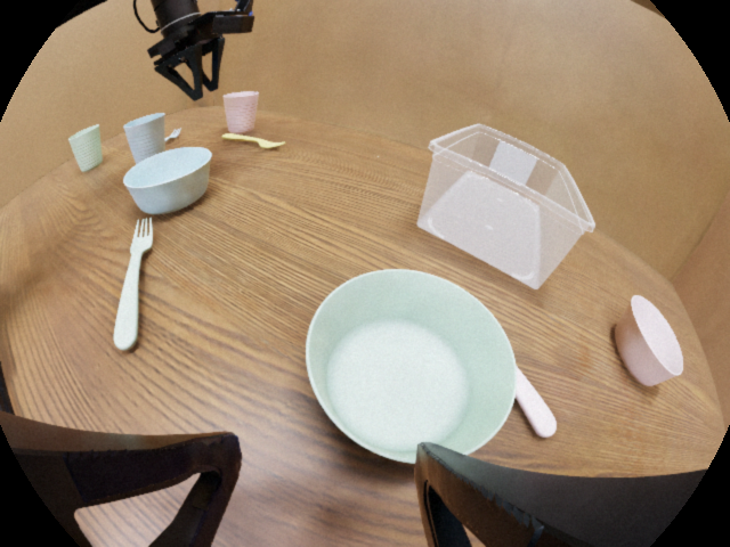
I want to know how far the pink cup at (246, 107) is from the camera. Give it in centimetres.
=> 43.4 cm.
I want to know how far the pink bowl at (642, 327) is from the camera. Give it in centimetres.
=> Roughly 22.5 cm from the viewpoint.
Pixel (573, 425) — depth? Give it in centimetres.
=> 15.1 cm.
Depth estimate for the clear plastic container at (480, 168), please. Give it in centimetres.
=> It's 21.2 cm away.
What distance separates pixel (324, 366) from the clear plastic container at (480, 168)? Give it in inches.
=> The distance is about 8.0 in.
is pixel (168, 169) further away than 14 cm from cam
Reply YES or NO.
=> YES
